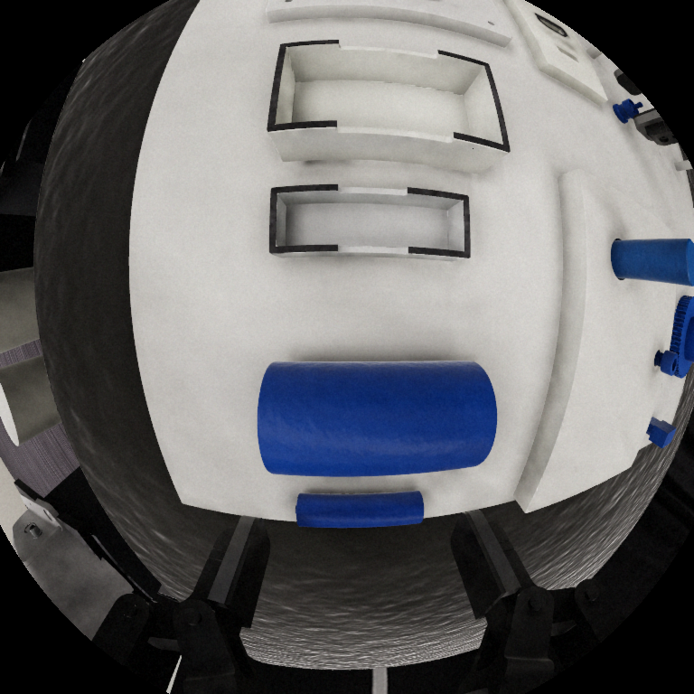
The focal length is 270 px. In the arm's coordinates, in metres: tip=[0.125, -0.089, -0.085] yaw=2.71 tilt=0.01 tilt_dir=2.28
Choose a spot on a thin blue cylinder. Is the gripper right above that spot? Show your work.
Thin blue cylinder: at (360, 511)
Where the gripper would land: (361, 523)
Offset right in the picture ≈ 0.000 m
Offset up in the picture ≈ 0.004 m
Picture right, in the arm's axes = (cos(yaw), sin(yaw)) = (cos(2.71), sin(2.71)) = (-0.908, 0.418)
Picture up, in the arm's axes = (-sin(yaw), cos(yaw)) = (-0.418, -0.908)
Move = offset right × picture right + offset up × picture up = 0.000 × (-0.908, 0.418) + 0.004 × (-0.418, -0.908) = (-0.002, -0.004) m
New position = tip + move = (0.125, -0.089) + (-0.002, -0.004) = (0.123, -0.093) m
Distance to move = √((-0.002)² + (-0.004)²) = 0.004 m
Lined up (within 0.02 m)? 0.004 < 0.02, so yes
